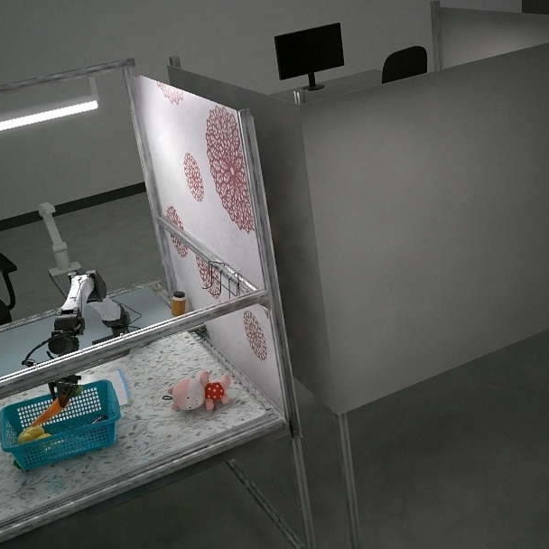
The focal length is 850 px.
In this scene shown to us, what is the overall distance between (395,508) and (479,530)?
0.336 metres

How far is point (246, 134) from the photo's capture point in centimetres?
223.8

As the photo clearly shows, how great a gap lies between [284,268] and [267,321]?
0.677 feet

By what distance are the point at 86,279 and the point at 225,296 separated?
0.478 meters

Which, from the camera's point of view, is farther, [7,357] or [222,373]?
[7,357]

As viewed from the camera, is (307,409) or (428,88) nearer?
(428,88)

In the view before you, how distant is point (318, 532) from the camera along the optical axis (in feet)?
10.543

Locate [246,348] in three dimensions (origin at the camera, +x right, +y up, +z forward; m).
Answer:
(-0.094, -0.250, 2.875)

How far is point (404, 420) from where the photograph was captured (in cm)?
380.1

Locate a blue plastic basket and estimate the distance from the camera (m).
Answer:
(9, 414), 2.661 m

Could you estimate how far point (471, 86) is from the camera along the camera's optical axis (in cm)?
251.8

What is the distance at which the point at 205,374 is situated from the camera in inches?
106.54

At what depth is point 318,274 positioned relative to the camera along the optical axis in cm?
249.6

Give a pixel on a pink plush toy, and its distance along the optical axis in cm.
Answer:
(191, 388), 266.2 cm

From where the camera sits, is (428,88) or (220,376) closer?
(428,88)

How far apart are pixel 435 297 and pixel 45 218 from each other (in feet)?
6.687

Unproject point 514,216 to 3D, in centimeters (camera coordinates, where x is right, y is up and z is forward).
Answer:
(78.3, 19.0, 275.7)

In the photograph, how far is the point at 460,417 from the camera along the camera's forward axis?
3.760m

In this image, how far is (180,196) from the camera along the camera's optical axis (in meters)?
3.037
